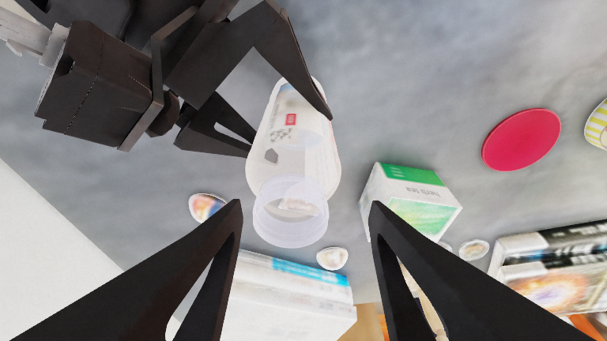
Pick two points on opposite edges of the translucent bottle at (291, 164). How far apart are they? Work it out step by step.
Real span ~ 5.4 cm
Edge pixels: (248, 153), (340, 178)
Apparent span = sqrt((340 - 248)**2 + (178 - 153)**2) = 95 px
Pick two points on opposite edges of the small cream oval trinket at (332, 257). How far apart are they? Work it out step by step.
Real span ~ 5.6 cm
Edge pixels: (316, 257), (347, 257)
Apparent span = 347 - 316 = 31 px
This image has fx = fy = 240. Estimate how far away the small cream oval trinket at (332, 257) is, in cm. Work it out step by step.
Depth = focal length * real span / apparent span = 240 * 5.6 / 31 = 43.4 cm
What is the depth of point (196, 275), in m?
0.07
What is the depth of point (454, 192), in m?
0.35
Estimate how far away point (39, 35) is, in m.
0.06
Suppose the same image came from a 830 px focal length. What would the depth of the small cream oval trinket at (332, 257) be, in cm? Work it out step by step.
Depth = focal length * real span / apparent span = 830 * 5.6 / 31 = 149.9 cm
